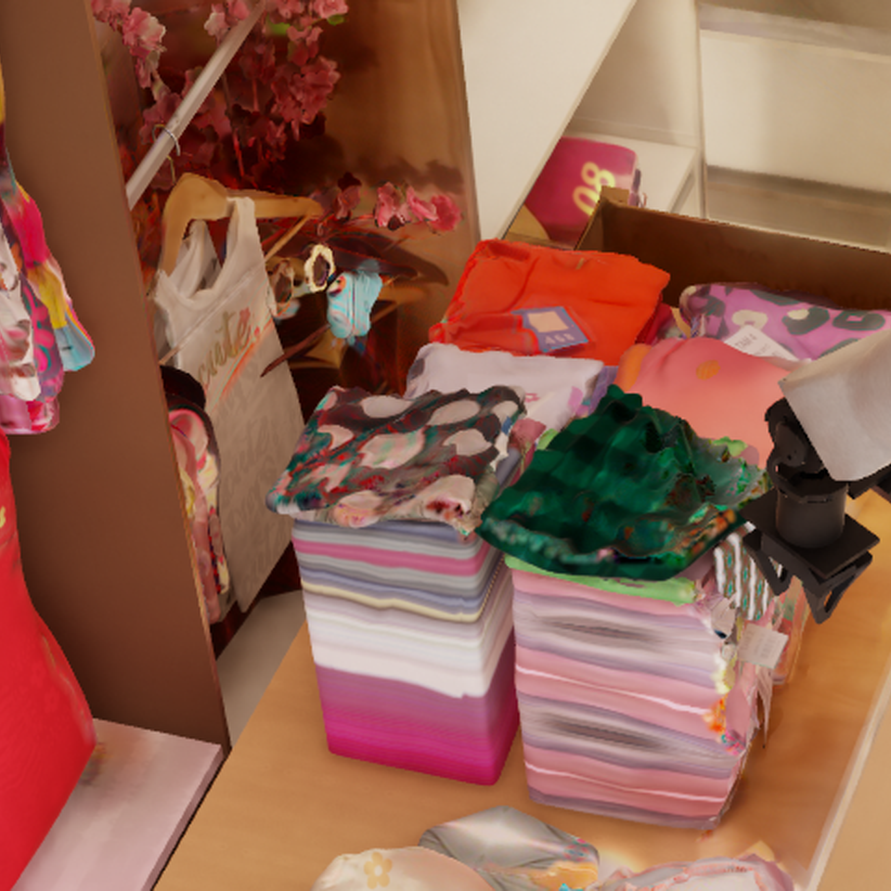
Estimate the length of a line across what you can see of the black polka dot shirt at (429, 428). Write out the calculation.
Physical size ≈ 21.6 cm
Endpoints: (293, 454), (527, 410)
Size in the image = √((527 - 293)² + (454 - 410)²) = 238 px
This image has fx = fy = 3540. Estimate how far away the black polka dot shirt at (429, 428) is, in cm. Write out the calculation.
Depth = focal length × physical size / size in the image = 3540 × 21.6 / 238 = 321.3 cm
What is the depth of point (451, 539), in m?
3.111
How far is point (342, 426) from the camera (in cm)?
323.3
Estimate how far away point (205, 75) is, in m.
3.867
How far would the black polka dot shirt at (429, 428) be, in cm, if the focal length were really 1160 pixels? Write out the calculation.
Depth = focal length × physical size / size in the image = 1160 × 21.6 / 238 = 105.3 cm
